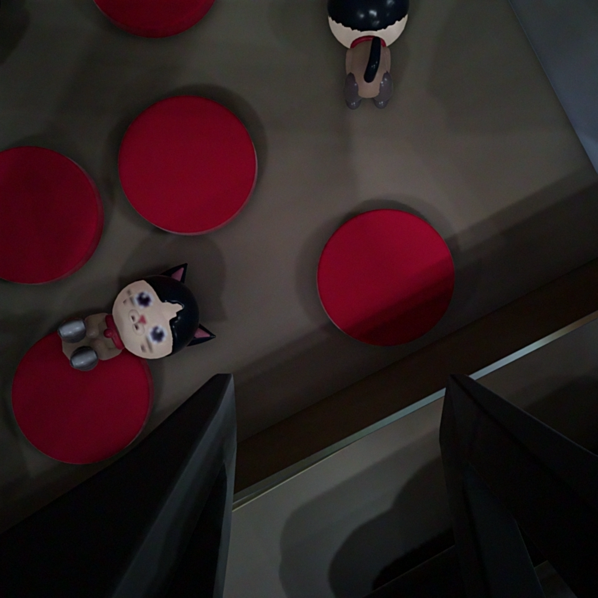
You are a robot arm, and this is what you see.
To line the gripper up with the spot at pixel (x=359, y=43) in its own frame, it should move 1 cm right and 4 cm up.
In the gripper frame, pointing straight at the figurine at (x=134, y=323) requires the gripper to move down.
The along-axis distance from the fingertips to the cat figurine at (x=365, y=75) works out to 11 cm.
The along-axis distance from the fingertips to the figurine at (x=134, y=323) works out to 7 cm.
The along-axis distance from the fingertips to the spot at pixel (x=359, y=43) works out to 12 cm.
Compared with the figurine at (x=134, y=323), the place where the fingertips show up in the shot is lower.
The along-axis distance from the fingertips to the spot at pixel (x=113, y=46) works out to 14 cm.
